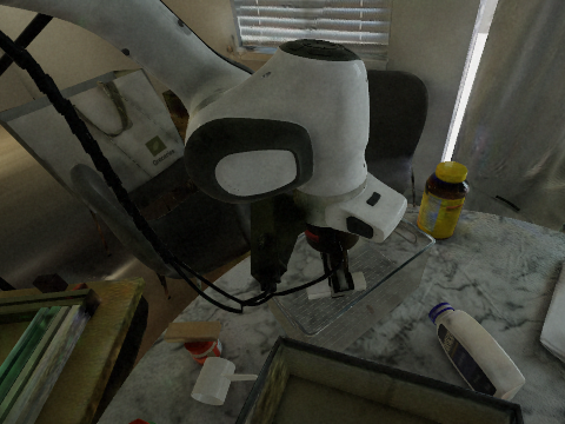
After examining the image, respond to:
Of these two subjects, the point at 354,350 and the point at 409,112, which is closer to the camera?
the point at 354,350

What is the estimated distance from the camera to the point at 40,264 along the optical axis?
6.035 feet

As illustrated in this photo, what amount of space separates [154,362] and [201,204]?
84.0 cm

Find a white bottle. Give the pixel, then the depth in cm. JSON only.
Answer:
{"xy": [499, 375], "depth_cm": 33.2}

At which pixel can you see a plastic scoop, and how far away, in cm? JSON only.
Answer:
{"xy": [207, 388], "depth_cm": 41.2}

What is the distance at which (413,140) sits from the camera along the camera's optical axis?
1355 millimetres

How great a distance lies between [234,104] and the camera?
0.804ft

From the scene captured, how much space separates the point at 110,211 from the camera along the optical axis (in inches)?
30.51

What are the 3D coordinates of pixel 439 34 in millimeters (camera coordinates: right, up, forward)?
(681, 764, 1189)

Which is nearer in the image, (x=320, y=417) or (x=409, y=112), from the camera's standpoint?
(x=320, y=417)

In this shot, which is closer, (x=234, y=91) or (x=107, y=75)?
(x=234, y=91)

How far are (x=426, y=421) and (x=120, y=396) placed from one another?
1.434 ft

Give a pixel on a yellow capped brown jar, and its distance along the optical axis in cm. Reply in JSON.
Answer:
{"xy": [447, 197], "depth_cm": 51.4}

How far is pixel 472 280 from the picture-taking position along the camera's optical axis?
0.508m

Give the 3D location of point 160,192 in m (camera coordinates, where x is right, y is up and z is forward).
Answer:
(-0.535, 0.089, 1.415)

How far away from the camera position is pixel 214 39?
74.31 inches

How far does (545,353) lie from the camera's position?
398 millimetres

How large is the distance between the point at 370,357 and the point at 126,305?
48.0 cm

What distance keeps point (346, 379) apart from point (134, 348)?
0.459 m

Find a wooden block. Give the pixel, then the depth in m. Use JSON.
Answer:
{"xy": [184, 336], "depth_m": 0.448}

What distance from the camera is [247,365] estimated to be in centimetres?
46.8
